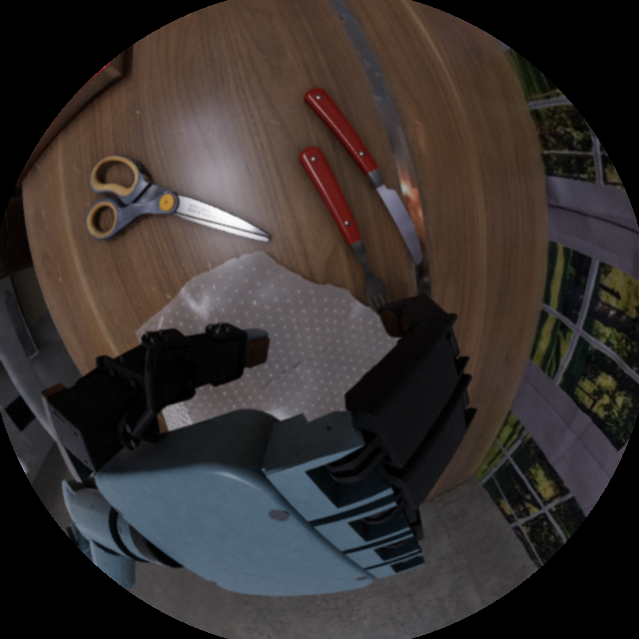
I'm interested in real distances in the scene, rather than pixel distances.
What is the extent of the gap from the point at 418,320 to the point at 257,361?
10.0 centimetres

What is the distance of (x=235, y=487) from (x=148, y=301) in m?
0.214

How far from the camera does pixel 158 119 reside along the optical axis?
112 mm

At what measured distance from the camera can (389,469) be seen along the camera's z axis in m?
0.054

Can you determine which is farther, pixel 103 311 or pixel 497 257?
pixel 497 257

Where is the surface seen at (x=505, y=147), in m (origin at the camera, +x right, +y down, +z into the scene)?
(0.230, -0.213, 0.157)

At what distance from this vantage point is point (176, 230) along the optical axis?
0.530 feet

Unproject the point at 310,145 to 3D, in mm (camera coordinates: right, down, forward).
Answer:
(-8, -143, 151)

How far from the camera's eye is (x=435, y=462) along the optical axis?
0.057 metres

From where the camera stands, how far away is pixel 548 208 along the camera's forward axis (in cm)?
19.3

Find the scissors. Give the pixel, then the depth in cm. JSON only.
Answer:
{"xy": [185, 207], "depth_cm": 15.0}

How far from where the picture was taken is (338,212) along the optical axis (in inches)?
6.61

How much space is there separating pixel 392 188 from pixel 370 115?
7.4 cm

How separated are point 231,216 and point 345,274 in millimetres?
111

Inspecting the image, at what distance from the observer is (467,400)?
0.084m

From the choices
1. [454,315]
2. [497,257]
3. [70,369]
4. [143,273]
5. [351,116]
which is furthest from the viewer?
[70,369]

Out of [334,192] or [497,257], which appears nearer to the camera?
[334,192]

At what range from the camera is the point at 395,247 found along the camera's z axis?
197 mm
